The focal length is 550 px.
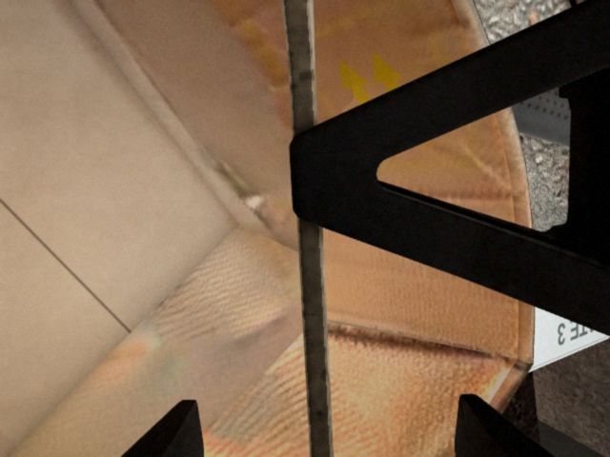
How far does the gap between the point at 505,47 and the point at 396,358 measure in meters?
0.224

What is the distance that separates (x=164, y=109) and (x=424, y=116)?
0.347m

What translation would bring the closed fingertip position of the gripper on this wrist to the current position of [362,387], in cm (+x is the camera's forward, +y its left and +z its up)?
(17.8, -2.5, -4.5)

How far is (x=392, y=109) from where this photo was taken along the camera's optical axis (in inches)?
3.51

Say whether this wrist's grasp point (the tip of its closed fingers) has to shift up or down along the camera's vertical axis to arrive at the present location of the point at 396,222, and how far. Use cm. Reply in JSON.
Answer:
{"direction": "up", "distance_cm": 3.8}

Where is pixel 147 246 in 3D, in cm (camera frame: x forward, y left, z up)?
(43.2, 12.5, -1.4)

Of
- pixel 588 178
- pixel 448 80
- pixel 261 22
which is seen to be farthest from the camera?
pixel 261 22

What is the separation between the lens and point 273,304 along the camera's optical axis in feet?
1.221

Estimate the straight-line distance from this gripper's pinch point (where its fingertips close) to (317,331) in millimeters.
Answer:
18

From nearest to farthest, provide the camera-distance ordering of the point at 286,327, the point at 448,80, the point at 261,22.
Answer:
the point at 448,80
the point at 261,22
the point at 286,327

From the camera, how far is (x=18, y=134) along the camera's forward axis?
38.0 cm

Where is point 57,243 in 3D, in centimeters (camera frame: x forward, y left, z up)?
(40.2, 18.2, -1.1)

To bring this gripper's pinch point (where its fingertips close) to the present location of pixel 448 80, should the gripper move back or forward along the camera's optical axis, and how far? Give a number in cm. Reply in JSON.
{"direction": "back", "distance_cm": 1.9}

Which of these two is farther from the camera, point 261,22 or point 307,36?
point 261,22

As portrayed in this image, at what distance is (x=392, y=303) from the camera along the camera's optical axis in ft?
0.966

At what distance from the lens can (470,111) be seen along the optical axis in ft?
0.284

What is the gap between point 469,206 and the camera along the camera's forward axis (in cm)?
24.0

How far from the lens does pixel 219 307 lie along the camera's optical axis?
0.401m

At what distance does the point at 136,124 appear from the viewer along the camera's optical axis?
41.5cm

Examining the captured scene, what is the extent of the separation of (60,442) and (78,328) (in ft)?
0.266

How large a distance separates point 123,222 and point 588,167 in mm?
368

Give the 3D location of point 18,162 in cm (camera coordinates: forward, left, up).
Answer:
(38.3, 20.1, 4.6)

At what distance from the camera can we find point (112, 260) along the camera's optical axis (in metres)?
0.422

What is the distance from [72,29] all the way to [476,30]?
30.1 cm

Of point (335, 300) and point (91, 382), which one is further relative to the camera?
point (91, 382)

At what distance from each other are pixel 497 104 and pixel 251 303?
0.316m

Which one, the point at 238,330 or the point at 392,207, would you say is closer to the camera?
the point at 392,207
